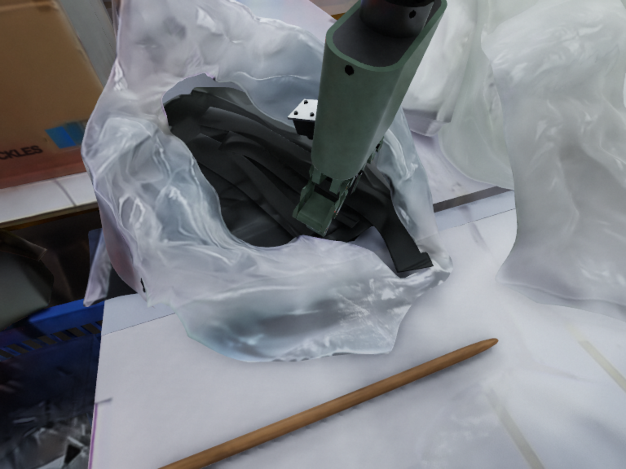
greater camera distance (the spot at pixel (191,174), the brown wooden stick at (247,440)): The spot at pixel (191,174)
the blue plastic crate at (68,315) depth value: 65 cm
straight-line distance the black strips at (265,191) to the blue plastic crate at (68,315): 56 cm
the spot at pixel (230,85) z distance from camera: 49 cm
